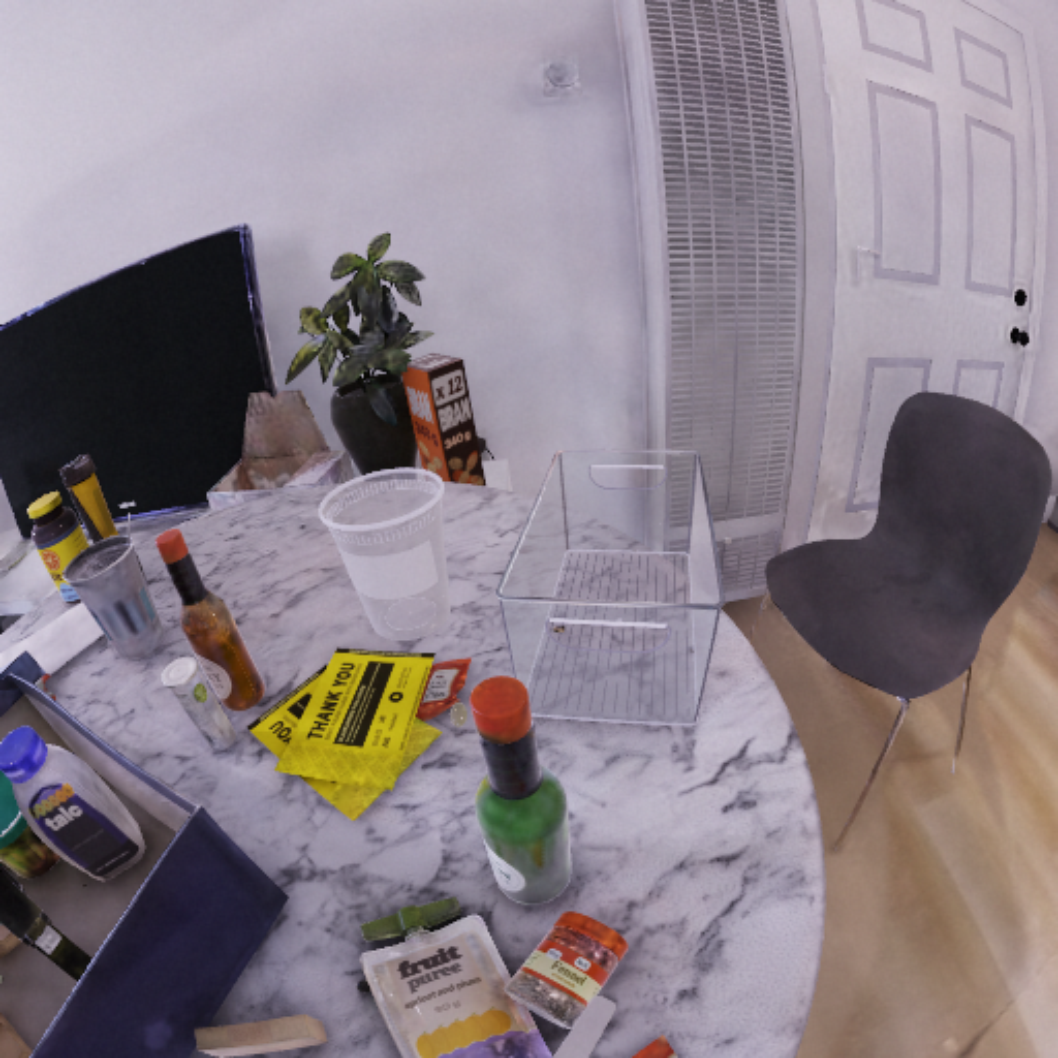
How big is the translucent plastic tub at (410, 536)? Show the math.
Physical span ~ 16.4 cm
Opposite edges: (379, 471), (389, 638)
Span in pixels = sqrt((389 - 379)**2 + (638 - 471)**2) = 167 px
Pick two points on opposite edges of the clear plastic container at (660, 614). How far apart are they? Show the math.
Physical span ~ 15.7 cm
Opposite edges: (498, 587), (722, 587)
Span in pixels = 722 - 498 = 224 px
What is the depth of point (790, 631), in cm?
149.4
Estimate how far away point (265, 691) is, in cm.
46.2
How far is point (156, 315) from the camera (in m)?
0.90
